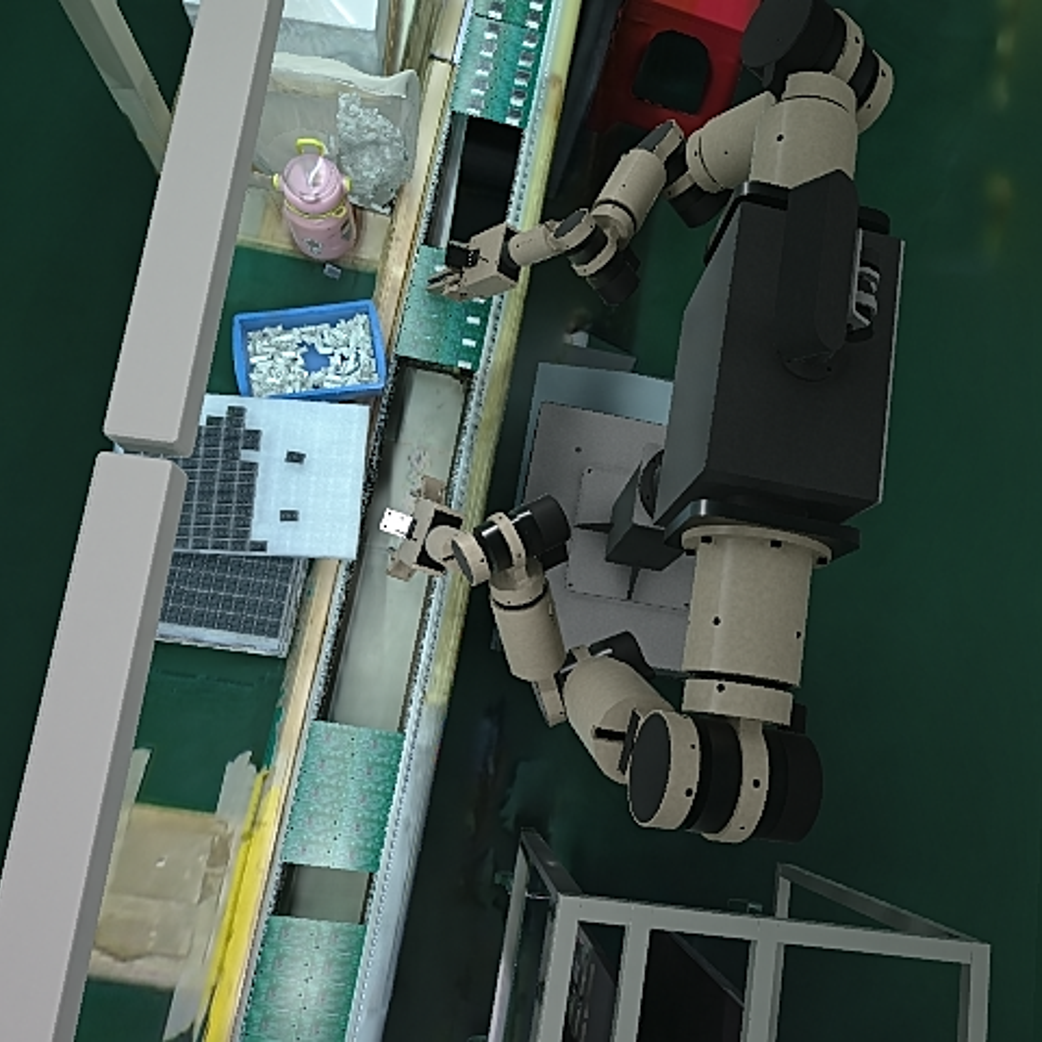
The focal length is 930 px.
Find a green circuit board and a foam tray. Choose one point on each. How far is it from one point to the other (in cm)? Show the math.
Green circuit board: pixel (322, 806), depth: about 125.8 cm
Foam tray: pixel (226, 593), depth: about 122.1 cm
Offset in the image plane: about 31.0 cm
Depth offset = 125.8 - 122.1 = 3.7 cm
Distance = sqrt(offset in the image plane^2 + depth offset^2) = sqrt(31.0^2 + 3.7^2) = 31.2 cm
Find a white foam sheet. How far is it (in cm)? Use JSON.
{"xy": [311, 424], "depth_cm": 127.6}
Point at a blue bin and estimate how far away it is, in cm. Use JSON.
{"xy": [242, 326], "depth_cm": 131.9}
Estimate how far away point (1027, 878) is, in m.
2.19
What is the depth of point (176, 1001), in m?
1.17
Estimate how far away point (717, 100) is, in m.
2.20
